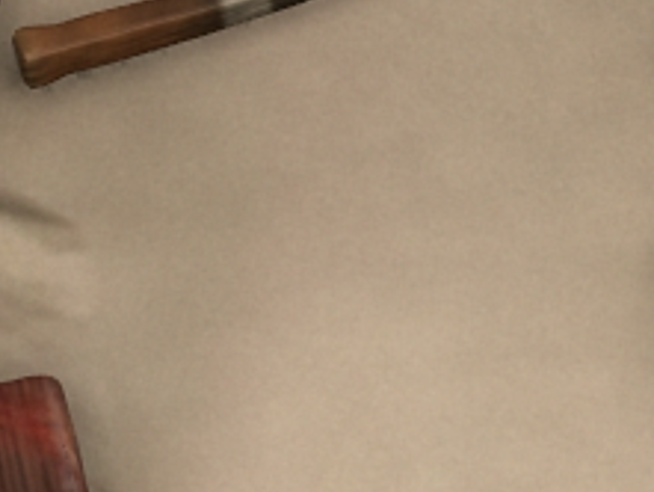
Q1. How far is point (x=516, y=111) from where the picture was taken? Give it in cm.
A1. 74.0

Q2. What depth does the camera see the brown handled chisel at pixel (x=152, y=22) at? Give it in cm.
A2. 74.7

Q3. Say the depth of point (x=383, y=143). Give it in cm.
A3. 73.6

Q4. Tell me the distance from the viewpoint to point (x=291, y=454). Give it in cm.
A4. 68.2

